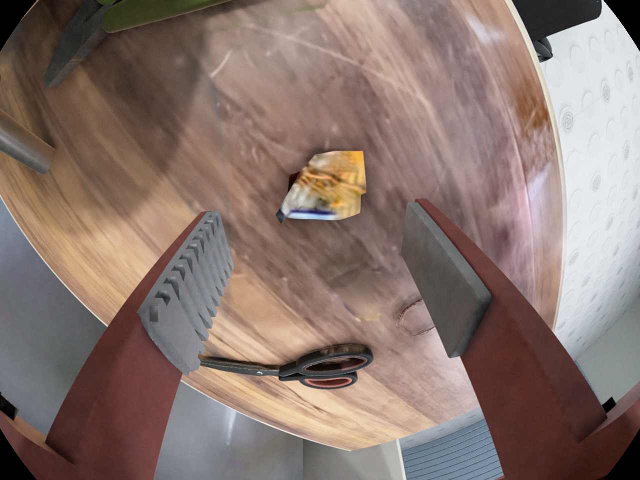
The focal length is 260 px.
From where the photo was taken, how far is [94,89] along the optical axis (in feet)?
0.24

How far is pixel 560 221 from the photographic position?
0.12 m

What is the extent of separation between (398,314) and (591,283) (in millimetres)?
1710

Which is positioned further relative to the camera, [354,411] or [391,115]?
[354,411]

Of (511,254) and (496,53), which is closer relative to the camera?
(496,53)

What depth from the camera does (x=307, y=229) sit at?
119 millimetres

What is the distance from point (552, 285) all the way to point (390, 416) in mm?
231

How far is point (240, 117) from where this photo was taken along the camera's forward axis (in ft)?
0.30

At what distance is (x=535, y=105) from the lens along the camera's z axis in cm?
8.6

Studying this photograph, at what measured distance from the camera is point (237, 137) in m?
0.10

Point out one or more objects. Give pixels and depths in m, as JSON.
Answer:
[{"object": "orange crumpled wrapper", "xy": [330, 199], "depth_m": 0.103}]

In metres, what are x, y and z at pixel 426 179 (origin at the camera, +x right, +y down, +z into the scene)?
(0.049, -0.028, 0.108)

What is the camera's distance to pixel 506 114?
0.09 m

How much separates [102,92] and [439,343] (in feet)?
0.88

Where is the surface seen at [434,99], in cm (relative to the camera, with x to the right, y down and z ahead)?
(4.8, -5.9, 8.9)

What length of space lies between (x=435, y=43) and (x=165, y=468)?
74.6 cm

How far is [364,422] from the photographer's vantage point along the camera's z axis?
259 mm

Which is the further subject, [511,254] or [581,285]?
[581,285]
